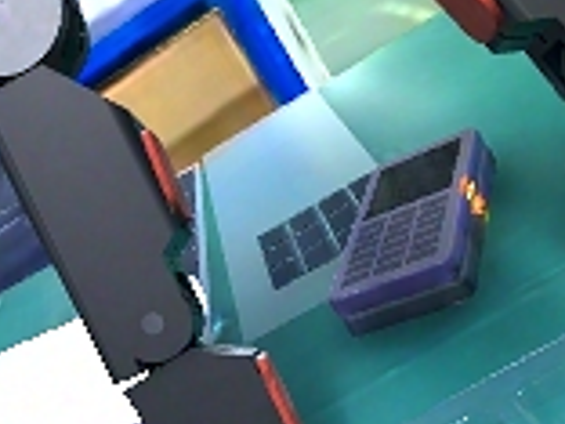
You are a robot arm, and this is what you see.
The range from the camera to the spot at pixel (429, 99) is 0.667 meters.
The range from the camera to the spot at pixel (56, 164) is 0.296 meters.
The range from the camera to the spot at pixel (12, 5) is 0.299 meters.
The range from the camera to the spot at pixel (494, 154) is 0.545 meters.
